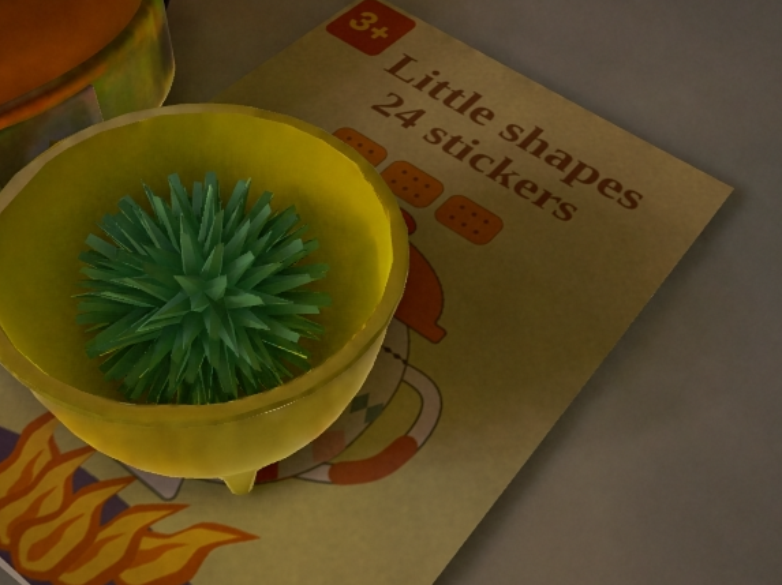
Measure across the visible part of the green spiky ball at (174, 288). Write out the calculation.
Real size: about 3.6 cm
Edge pixels: (91, 288), (311, 288)
Size in pixels = 311 - 91 = 220 px
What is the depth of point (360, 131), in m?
0.198
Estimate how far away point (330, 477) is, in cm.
14.9
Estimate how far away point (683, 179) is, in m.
0.199
